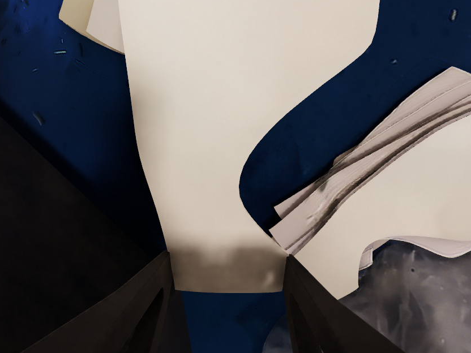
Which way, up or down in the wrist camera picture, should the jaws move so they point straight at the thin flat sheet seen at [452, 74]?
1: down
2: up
2: up
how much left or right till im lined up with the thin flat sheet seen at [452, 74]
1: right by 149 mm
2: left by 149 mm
1: right by 149 mm
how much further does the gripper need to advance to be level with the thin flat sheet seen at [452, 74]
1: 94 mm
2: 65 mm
1: 94 mm
